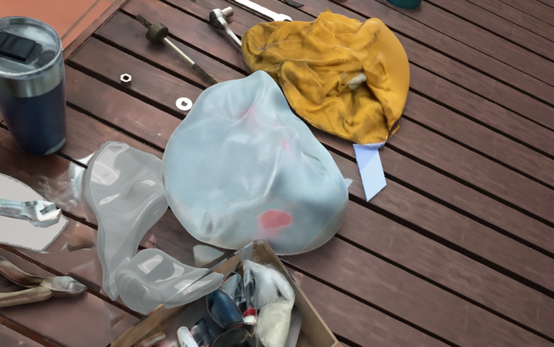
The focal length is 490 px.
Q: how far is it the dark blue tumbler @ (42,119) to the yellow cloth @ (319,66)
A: About 16.5 inches
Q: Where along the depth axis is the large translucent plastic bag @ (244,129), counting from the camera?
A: About 20.9 inches
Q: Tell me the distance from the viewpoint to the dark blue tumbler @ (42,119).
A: About 22.7 inches
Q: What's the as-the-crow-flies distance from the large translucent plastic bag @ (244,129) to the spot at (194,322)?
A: About 9.1 inches
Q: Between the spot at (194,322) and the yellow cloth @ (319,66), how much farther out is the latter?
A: About 8.5 inches
